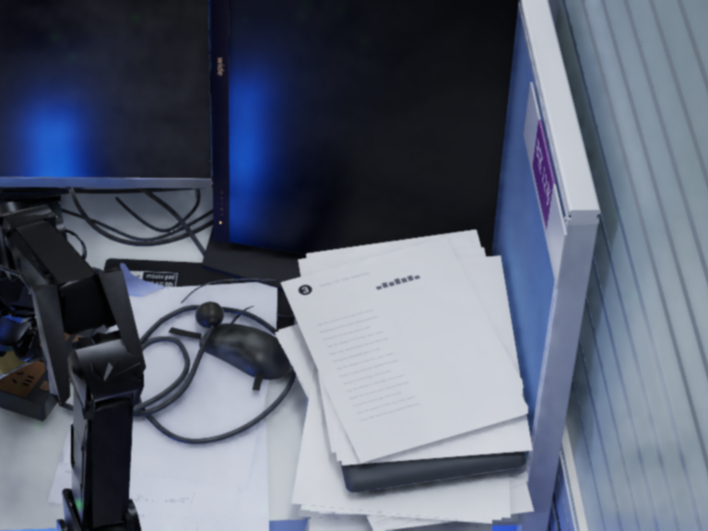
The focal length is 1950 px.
### the depth at the spot at <364, 221> (feet)? Just the number.
8.0

### Has the spot at <337, 465> got more than 10 ft of space between it and the camera? Write 1 for yes and 0 for no.
0

### Has the spot at <615, 468> got more than 3 ft of space between it and the camera? Write 1 for yes and 0 for no.
1

### what is distance between the spot at <615, 468> and the spot at <364, 221>
Report lengths in feet. Just the number.
1.9

### What is the depth value of the spot at <356, 42> (feet)? Just the number.
7.4

### Find the depth of the spot at <623, 91>. Report lengths in feet. Just the number.
6.3

### Work out how far the spot at <40, 53> is from the camera's viewpoint. Report lengths in feet. Just the number.
7.5

